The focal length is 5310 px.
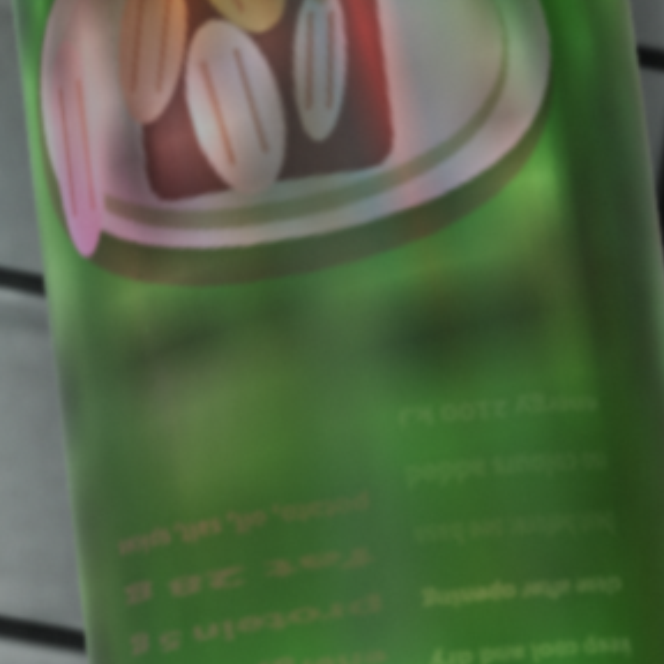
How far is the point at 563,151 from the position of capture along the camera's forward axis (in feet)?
1.73

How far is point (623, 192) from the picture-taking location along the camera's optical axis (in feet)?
1.75

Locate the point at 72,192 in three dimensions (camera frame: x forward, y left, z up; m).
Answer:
(0.534, 0.026, 0.014)

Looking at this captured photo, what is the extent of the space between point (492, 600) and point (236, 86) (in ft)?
0.18

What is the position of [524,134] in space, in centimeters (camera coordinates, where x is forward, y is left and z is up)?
(52.4, -1.9, 1.9)

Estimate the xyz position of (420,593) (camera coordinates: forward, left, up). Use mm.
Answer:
(512, -9, -25)

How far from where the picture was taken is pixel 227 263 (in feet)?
1.70

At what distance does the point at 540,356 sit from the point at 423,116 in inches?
1.03

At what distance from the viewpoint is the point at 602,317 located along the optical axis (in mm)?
526

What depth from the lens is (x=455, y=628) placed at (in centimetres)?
51.2

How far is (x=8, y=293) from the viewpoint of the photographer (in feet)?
1.90

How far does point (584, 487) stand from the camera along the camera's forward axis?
52.0 centimetres

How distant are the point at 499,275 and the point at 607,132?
2.3 cm

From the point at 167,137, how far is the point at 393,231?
0.082 feet

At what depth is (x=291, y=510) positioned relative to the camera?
515 mm

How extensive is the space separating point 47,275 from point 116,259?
1.7 centimetres

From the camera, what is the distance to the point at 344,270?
0.52 meters
